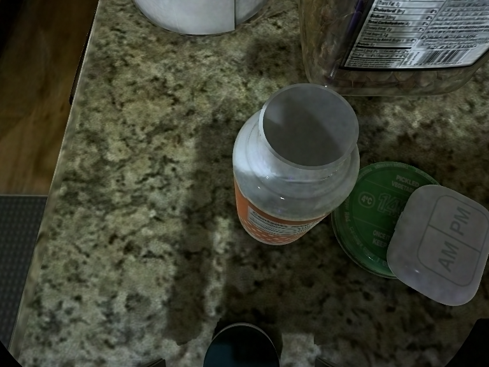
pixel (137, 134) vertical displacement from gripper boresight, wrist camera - 10.3 centimeters up.
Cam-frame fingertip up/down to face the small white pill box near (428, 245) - Up.
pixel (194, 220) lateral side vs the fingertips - Left.
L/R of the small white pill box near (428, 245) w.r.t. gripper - Right.
